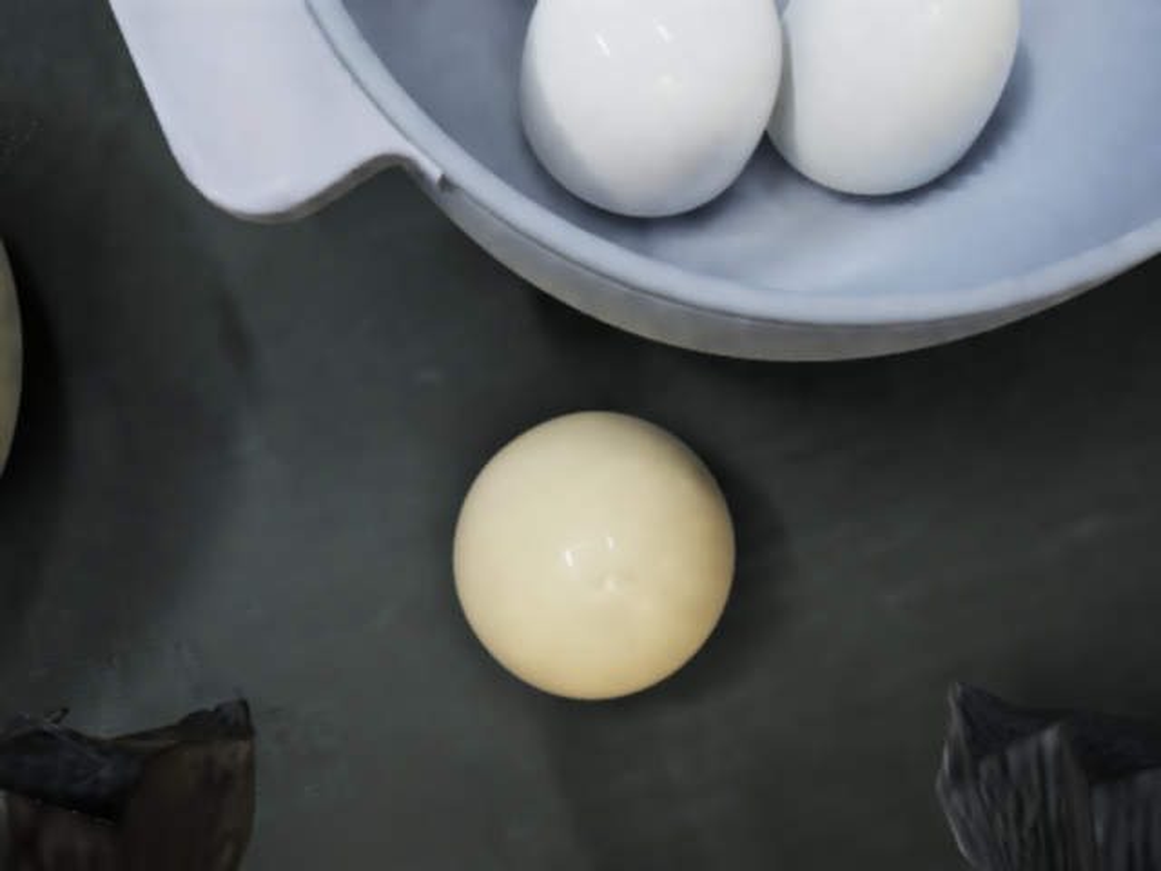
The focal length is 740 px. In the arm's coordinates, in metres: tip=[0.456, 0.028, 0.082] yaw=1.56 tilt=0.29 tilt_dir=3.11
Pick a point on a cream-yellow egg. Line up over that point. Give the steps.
Cream-yellow egg: pixel (588, 556)
Spot straight below the gripper: (593, 688)
Error right in the picture ≈ -0.001 m
Error up in the picture ≈ 0.017 m
Picture right, in the arm's axes = (cos(yaw), sin(yaw)) = (cos(1.56), sin(1.56)) = (0.011, 1.000)
Picture up, in the arm's axes = (-sin(yaw), cos(yaw)) = (-1.000, 0.011)
Move = error right · picture right + error up · picture up = -0.001 · (0.011, 1.000) + 0.017 · (-1.000, 0.011) = (-0.017, -0.001) m
Goal = tip + move = (0.456, 0.028) + (-0.017, -0.001) = (0.439, 0.027) m
Length of the move = √((-0.017)² + (-0.001)²) = 0.017 m
Lined up before the move (within 0.02 m)? 0.017 < 0.02, so yes
